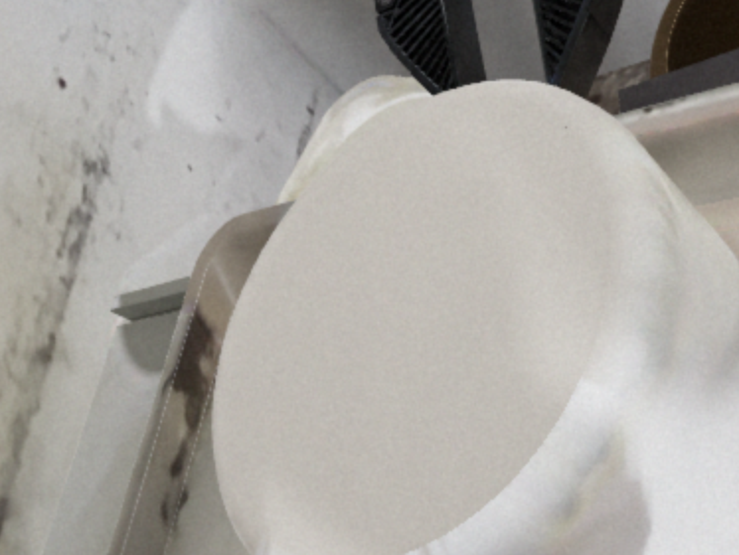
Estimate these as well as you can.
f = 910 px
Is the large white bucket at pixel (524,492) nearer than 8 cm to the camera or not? no
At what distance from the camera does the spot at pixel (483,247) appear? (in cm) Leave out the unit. 21.9
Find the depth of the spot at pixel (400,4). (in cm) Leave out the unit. 30.7
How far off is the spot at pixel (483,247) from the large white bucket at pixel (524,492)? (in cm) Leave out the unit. 6.4
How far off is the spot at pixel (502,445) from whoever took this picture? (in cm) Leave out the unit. 18.9
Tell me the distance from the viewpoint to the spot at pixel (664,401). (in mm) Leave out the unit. 186
